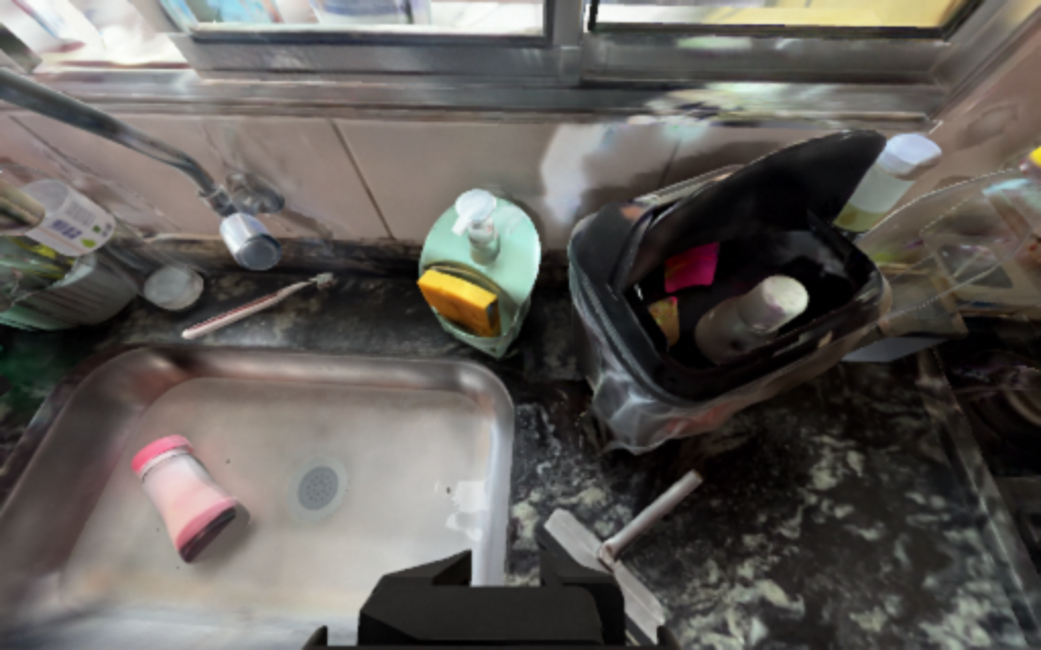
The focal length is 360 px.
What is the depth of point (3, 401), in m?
0.433
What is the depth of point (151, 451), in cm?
47.8
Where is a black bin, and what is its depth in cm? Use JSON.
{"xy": [791, 222], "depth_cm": 27.1}
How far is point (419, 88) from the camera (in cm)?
29.6
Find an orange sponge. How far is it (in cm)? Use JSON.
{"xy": [454, 305], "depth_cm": 36.3}
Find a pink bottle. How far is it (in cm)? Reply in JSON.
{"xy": [208, 510], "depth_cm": 44.4}
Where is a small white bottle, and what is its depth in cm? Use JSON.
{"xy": [757, 315], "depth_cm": 25.2}
